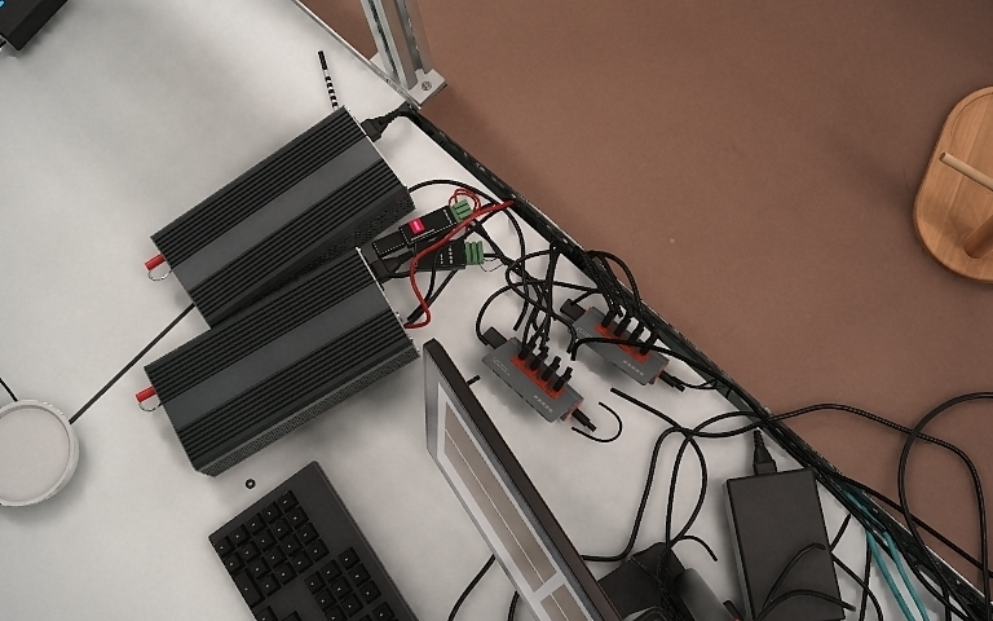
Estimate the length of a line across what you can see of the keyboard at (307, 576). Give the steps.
True span ≈ 13.1 cm
Endpoints: (252, 612), (367, 539)
Span in pixels = √((367 - 252)² + (612 - 539)²) = 136 px
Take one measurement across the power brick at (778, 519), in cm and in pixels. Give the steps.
True span ≈ 8.6 cm
Endpoints: (730, 530), (822, 510)
Span in pixels = √((822 - 730)² + (530 - 510)²) = 94 px
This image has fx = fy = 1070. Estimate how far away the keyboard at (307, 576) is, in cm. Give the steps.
Depth = focal length × true span / span in pixels = 1070 × 13.1 / 136 = 103.1 cm
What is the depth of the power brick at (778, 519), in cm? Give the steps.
Depth = focal length × true span / span in pixels = 1070 × 8.6 / 94 = 97.9 cm
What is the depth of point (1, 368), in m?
1.13
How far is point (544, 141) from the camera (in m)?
1.15
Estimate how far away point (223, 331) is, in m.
1.06
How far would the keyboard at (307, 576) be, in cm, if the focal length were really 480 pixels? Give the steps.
Depth = focal length × true span / span in pixels = 480 × 13.1 / 136 = 46.2 cm
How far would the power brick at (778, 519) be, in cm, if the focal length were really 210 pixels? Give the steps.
Depth = focal length × true span / span in pixels = 210 × 8.6 / 94 = 19.2 cm
